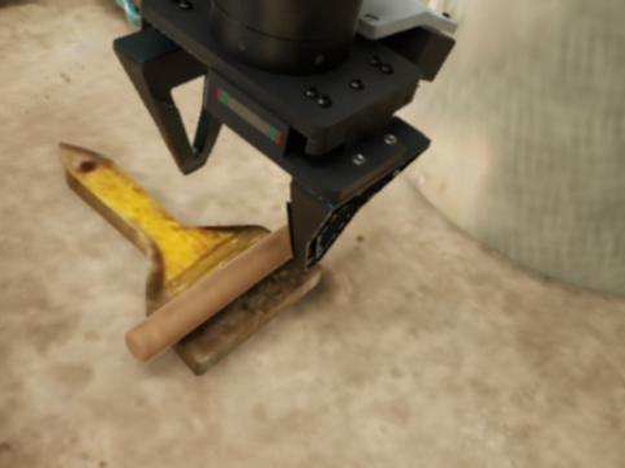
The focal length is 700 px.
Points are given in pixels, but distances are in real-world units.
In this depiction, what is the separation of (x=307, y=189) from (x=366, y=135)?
34 millimetres

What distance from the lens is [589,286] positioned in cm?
47.2

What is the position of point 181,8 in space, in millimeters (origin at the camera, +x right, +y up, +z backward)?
(-52, 90, -278)

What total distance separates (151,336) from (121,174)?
0.14 metres

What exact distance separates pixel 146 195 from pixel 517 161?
0.24 meters

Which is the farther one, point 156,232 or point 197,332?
point 156,232

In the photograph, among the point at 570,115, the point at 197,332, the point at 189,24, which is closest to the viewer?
the point at 189,24

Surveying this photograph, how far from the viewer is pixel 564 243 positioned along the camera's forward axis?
1.503 ft

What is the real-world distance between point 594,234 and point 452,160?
0.10m

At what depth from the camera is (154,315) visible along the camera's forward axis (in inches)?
14.11

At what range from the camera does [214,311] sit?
37.6cm

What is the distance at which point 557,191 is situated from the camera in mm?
442

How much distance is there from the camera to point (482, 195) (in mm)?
471

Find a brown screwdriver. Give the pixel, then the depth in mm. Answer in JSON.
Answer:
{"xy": [145, 339], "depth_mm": 346}

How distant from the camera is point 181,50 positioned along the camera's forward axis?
12.10 inches

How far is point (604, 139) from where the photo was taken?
16.34 inches

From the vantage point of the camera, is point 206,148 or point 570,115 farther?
point 570,115

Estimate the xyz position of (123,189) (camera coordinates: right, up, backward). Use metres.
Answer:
(-0.119, 0.028, -0.440)
